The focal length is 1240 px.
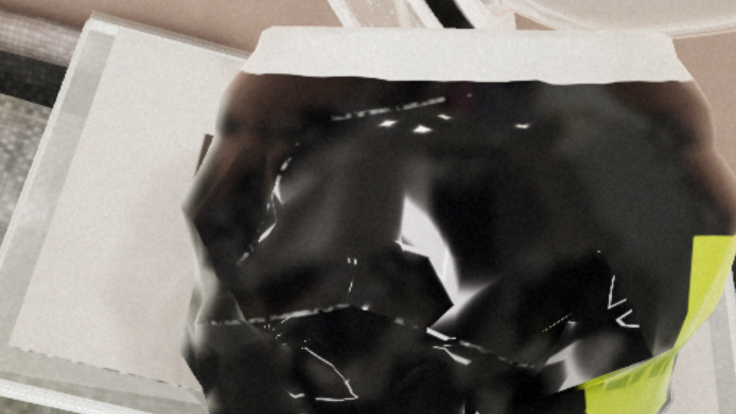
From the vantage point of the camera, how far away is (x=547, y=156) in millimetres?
117

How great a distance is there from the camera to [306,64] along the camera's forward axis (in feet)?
0.413

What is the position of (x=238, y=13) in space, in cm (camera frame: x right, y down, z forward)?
(-2.4, -3.6, 22.9)

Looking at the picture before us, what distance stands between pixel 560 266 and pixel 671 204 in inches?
0.52

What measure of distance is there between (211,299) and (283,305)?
0.041 ft

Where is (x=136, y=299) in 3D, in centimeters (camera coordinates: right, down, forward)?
(-3.5, 1.4, 18.9)

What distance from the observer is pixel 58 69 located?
23.2 centimetres

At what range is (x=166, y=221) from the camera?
0.658ft

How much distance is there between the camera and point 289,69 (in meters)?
0.127

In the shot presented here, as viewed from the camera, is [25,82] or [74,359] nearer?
[74,359]

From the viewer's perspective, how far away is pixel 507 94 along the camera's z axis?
118 mm

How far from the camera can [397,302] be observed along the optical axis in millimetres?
120

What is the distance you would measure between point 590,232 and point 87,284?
0.095 metres

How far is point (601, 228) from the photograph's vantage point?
0.391 feet

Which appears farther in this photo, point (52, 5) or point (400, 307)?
point (52, 5)

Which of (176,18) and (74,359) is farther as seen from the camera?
(176,18)
